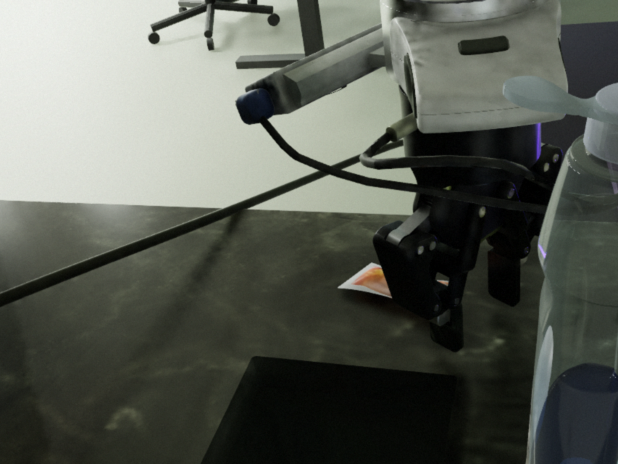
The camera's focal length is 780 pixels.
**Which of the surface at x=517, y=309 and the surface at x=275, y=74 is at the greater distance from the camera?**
The surface at x=517, y=309.

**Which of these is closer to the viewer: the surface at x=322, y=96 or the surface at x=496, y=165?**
The surface at x=496, y=165.

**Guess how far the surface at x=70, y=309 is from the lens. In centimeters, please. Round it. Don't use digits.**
Fifty-nine centimetres.

